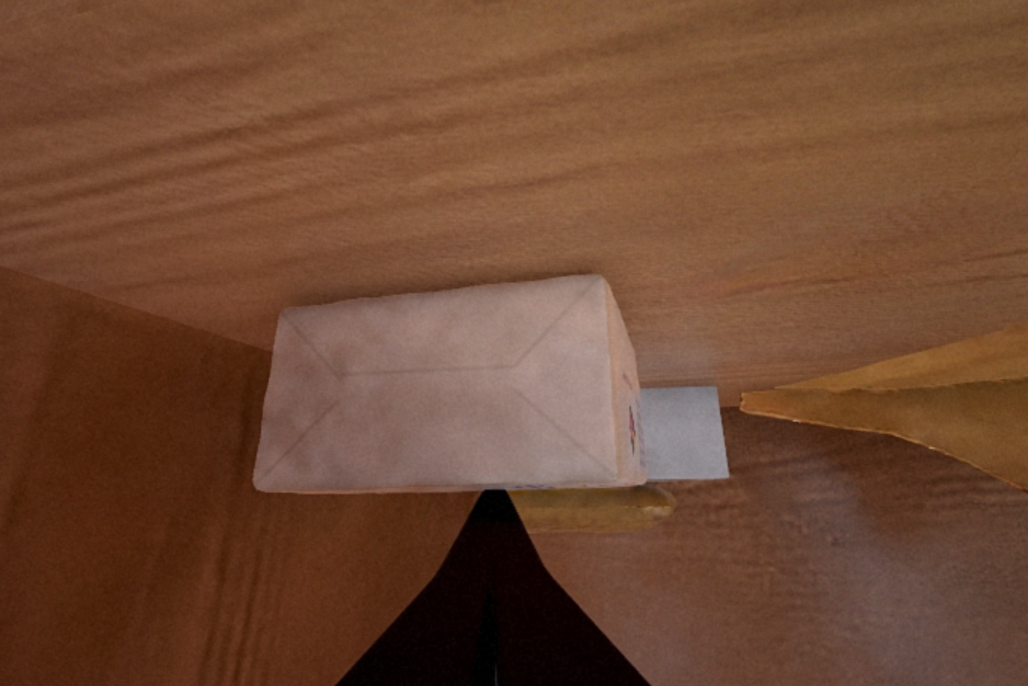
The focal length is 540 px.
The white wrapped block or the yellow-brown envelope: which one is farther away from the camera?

the yellow-brown envelope

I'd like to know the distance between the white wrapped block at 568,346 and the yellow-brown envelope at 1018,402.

18.2 cm

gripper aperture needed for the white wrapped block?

3.7 cm

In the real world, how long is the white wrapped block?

7.6 cm

